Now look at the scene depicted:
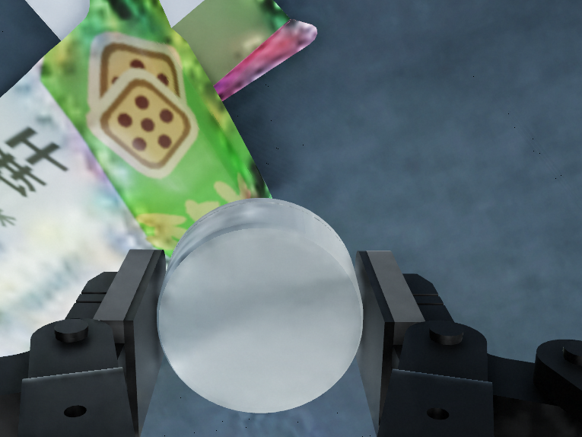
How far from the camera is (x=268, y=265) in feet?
0.464

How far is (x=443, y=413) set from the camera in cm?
8.6

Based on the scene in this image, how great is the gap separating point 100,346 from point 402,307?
0.050 m

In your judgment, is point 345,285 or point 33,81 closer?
point 345,285

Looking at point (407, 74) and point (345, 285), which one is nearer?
point (345, 285)

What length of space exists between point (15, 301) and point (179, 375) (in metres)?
0.141

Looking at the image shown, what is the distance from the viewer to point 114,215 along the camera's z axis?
24.4 cm

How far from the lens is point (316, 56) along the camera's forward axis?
0.280 m

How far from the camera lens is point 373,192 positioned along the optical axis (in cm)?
29.5

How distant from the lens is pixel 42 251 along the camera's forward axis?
10.02 inches

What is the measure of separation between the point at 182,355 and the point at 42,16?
14.1 cm

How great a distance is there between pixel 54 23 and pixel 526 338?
0.216 metres

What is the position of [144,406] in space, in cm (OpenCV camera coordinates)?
(-2.6, 3.3, 13.2)

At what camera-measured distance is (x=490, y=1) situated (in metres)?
0.274

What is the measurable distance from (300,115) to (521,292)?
0.373 ft

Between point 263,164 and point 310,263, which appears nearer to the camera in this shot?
point 310,263

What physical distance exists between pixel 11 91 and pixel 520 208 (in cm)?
19.1

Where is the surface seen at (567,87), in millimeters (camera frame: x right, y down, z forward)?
(102, -48, 283)

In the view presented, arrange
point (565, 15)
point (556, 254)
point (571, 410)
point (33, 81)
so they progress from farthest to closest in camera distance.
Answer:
point (556, 254) → point (565, 15) → point (33, 81) → point (571, 410)

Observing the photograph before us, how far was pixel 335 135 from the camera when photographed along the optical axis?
0.289 metres

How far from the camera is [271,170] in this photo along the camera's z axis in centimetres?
29.3

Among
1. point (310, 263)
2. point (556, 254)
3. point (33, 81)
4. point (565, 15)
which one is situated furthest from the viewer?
point (556, 254)

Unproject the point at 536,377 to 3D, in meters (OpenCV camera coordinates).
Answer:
(0.035, 0.023, 0.110)
